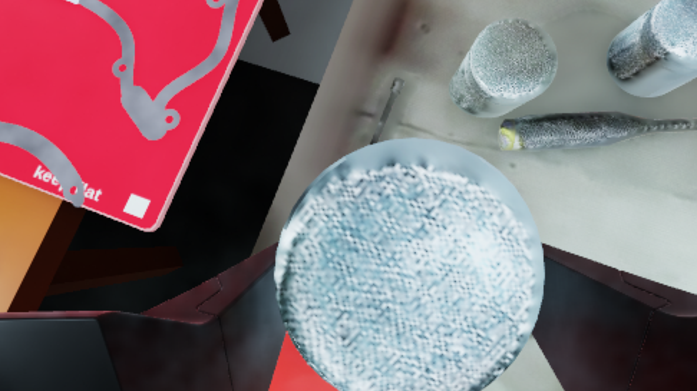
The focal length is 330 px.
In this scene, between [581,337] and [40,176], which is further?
[40,176]

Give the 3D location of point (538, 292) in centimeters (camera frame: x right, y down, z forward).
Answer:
(4.4, 2.3, 7.7)

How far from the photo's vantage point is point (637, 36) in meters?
0.23

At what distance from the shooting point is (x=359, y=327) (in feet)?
0.24

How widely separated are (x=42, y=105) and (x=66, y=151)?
34 millimetres

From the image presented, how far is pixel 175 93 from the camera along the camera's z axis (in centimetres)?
20.0

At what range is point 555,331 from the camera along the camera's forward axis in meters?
0.08

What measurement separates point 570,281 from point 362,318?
0.05 meters

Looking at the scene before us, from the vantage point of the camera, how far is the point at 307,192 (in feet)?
0.25

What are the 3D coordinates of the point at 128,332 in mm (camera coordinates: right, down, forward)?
(-25, 16, 39)

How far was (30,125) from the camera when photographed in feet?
0.67

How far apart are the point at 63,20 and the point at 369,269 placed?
10.24 inches

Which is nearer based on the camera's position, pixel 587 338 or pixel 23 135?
pixel 587 338

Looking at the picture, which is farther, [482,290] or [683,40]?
[683,40]

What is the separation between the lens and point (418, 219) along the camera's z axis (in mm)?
74

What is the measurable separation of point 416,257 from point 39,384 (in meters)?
0.06

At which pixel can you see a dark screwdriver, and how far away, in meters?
(608, 133), 0.242 meters

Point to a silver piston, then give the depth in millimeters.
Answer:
(432,225), 74 millimeters

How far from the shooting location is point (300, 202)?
0.08 metres
